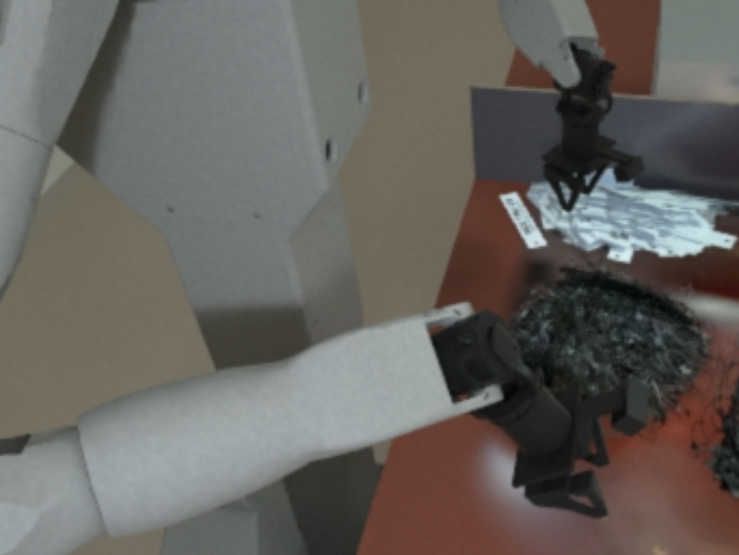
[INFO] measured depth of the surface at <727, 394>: 111.8 centimetres.
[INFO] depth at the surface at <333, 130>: 86.2 centimetres.
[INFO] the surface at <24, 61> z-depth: 56.8 centimetres.
